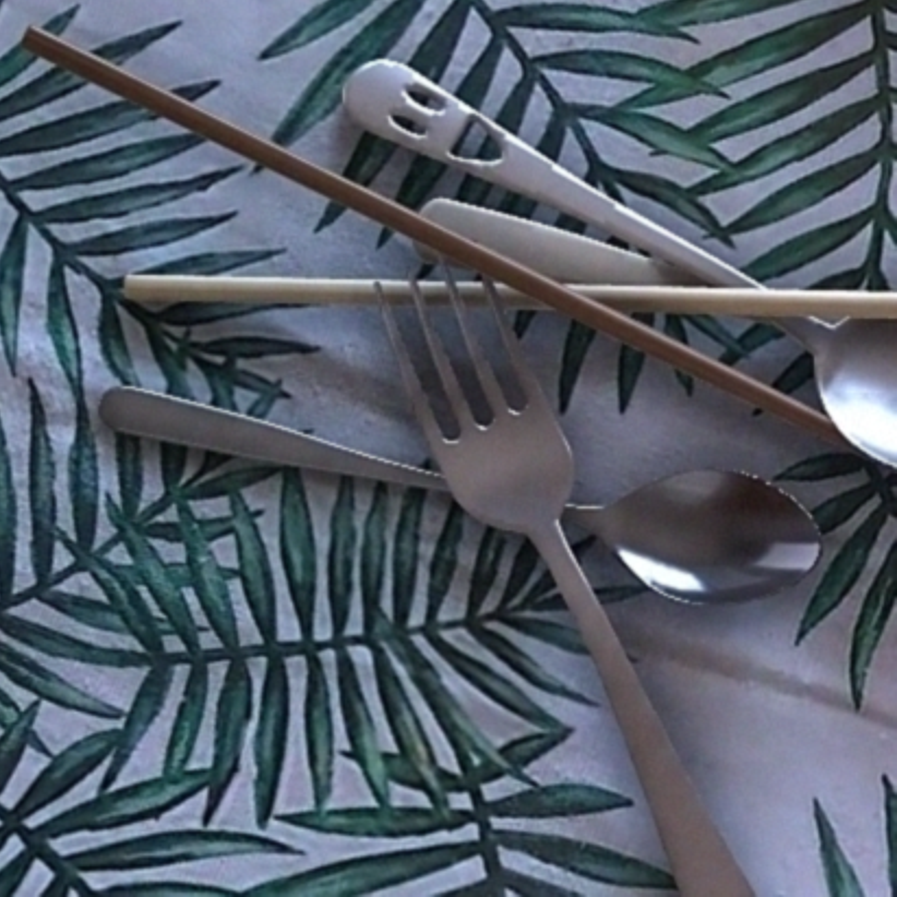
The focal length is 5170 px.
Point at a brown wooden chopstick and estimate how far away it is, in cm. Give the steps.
Position in the image: (734, 380)
Endpoints: (24, 35), (842, 435)
Span in pixels = √((842 - 24)² + (435 - 35)²) = 911 px
Actual span ≈ 19.3 cm
Depth = focal length × actual span / span in pixels = 5170 × 19.3 / 911 = 109.5 cm
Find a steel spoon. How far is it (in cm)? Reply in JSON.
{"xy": [551, 188], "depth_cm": 111.9}
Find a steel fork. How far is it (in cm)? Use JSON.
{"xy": [537, 483], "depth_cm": 110.2}
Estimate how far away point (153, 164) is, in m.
1.127
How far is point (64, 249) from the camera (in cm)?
112.1
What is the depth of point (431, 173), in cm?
112.7
